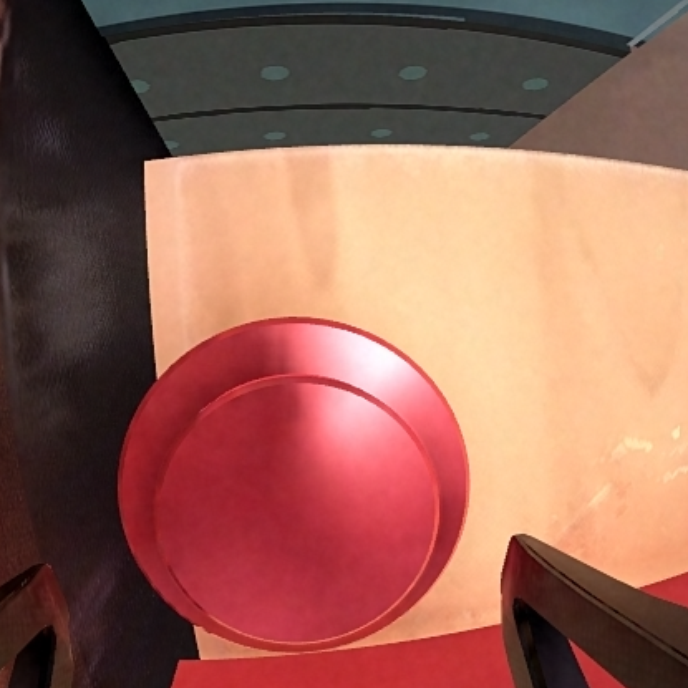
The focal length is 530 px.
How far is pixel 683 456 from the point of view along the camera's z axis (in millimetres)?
168

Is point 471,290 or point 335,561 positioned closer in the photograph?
point 335,561

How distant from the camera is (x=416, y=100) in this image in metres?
0.36

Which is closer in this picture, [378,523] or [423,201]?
[378,523]

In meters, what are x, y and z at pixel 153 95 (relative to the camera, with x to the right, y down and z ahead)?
(-0.124, -0.170, 0.315)

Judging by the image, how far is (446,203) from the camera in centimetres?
15.5

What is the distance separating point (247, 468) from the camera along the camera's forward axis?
4.50 inches

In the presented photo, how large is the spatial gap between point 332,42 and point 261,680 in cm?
31.1

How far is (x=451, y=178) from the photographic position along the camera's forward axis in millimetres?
155

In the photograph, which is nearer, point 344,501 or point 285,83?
point 344,501

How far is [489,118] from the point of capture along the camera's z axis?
40.0cm

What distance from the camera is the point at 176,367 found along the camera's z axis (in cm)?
12.8

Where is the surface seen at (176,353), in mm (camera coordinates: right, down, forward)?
(-48, 2, 146)

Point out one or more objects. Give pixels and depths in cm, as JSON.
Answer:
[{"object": "red lid", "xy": [227, 521], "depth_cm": 11.4}]

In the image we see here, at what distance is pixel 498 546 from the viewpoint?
0.16 metres

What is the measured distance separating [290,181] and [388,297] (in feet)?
0.14

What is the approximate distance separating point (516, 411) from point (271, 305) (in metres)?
0.08

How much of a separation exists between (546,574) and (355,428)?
54mm
